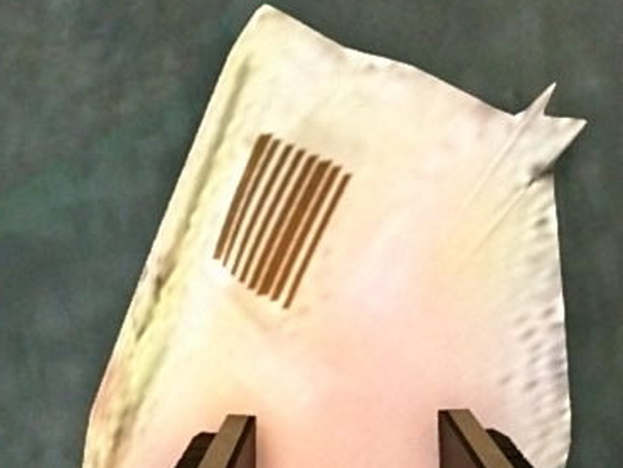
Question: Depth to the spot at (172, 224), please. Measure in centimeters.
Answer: Roughly 16.7 cm.

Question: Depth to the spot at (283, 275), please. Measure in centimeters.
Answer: Roughly 15.3 cm.

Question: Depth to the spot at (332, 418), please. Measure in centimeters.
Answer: Roughly 14.5 cm.

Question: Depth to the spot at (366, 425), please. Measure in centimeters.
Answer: Roughly 14.5 cm.

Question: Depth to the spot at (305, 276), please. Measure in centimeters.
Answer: Roughly 15.3 cm.

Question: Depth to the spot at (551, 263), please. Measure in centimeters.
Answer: Roughly 16.4 cm.

